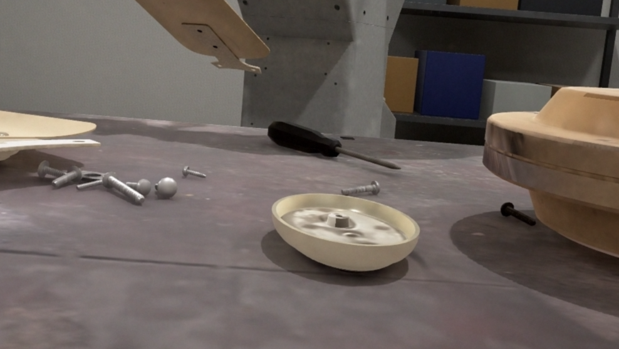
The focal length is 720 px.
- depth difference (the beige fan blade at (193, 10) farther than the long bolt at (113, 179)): 41.6 cm
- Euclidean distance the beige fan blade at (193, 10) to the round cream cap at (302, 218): 53.3 cm
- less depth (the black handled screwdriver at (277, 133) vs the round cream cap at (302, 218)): The round cream cap
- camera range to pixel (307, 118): 108.4 cm
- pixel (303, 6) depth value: 102.7 cm
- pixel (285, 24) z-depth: 106.5 cm
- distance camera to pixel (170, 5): 79.4 cm
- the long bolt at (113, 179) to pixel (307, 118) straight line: 72.1 cm
